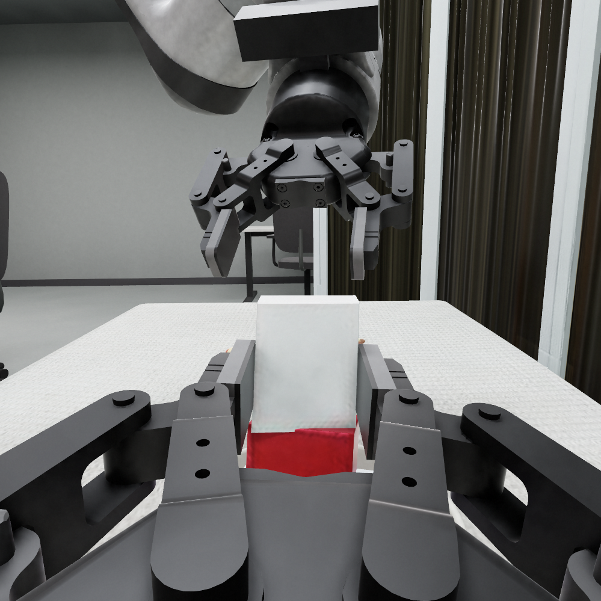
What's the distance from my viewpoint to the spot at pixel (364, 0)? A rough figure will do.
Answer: Roughly 11 inches.
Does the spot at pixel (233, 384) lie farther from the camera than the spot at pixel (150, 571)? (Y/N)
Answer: Y.
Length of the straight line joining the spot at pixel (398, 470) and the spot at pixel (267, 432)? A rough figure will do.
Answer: Roughly 3 inches.
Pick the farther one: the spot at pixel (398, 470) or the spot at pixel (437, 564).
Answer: The spot at pixel (398, 470).
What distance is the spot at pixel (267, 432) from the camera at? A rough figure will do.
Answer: Roughly 6 inches.
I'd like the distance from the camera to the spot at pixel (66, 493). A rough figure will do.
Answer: Roughly 3 inches.
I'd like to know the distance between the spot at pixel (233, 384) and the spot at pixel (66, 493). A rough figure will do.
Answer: Roughly 2 inches.
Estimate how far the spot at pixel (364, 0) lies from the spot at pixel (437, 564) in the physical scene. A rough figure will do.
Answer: Roughly 12 inches.
